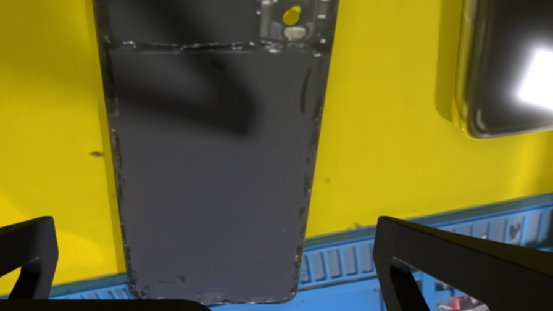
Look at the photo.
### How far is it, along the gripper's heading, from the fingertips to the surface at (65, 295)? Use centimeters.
5.3 cm

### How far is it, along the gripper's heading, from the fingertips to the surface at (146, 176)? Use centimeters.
4.0 cm

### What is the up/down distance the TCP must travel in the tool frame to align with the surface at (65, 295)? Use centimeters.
6.3 cm down

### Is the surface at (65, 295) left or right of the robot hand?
Left

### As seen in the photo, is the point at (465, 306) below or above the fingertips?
Below

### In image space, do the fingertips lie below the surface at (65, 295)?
No

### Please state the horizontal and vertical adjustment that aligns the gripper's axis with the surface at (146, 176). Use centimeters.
2.5 cm to the left; 0.2 cm up

